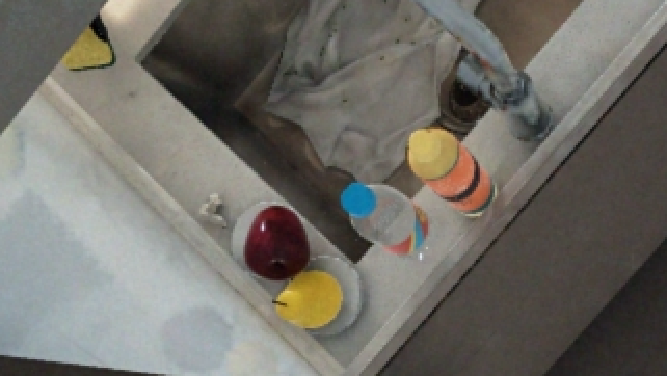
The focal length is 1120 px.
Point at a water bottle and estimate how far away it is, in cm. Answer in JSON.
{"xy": [408, 242], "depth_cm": 115.7}
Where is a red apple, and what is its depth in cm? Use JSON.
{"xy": [275, 254], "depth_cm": 120.7}
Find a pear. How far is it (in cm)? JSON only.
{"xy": [314, 291], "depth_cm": 121.0}
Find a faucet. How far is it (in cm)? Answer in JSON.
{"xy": [524, 123], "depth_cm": 116.6}
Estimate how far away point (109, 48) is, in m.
1.336
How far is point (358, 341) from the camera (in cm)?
125.4
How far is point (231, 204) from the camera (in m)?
1.322
